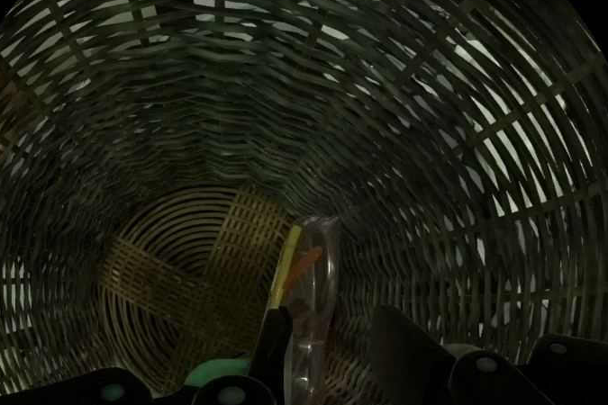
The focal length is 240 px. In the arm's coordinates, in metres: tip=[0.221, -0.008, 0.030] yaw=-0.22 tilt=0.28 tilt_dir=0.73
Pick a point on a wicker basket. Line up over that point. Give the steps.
Wicker basket: pixel (179, 297)
Spot straight below the gripper: (298, 309)
Offset right in the picture ≈ -0.074 m
Offset up in the picture ≈ 0.001 m
Picture right, in the arm's axes = (cos(yaw), sin(yaw)) = (cos(-0.22), sin(-0.22)) = (0.976, -0.218)
Picture up, in the arm's axes = (-sin(yaw), cos(yaw)) = (0.218, 0.976)
Move = offset right × picture right + offset up × picture up = -0.074 × (0.976, -0.218) + 0.001 × (0.218, 0.976) = (-0.072, 0.017) m
Target = tip + move = (0.221, -0.008) + (-0.072, 0.017) = (0.149, 0.009) m
Distance to move = √((-0.072)² + 0.017²) = 0.074 m
Lined up already (within 0.02 m)? 0.074 ≥ 0.02, so no
